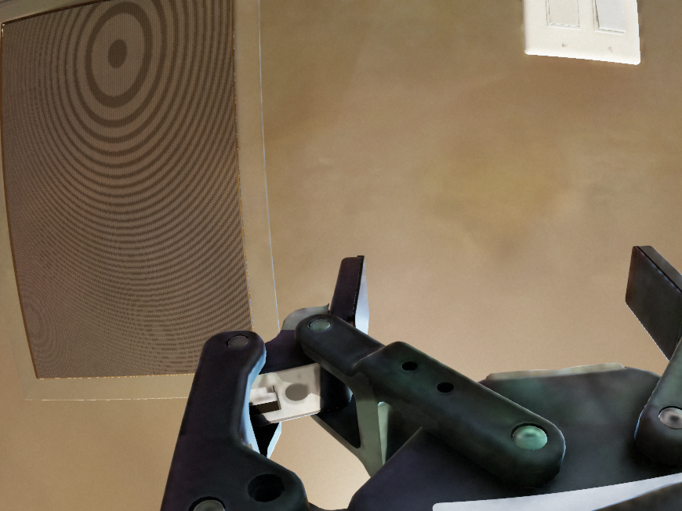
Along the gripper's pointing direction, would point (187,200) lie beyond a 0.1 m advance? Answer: yes
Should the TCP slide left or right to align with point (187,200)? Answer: left
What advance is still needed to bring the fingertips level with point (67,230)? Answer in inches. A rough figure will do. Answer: 7
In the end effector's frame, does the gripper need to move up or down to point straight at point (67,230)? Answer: down
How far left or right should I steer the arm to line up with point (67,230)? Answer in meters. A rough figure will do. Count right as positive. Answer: -0.31
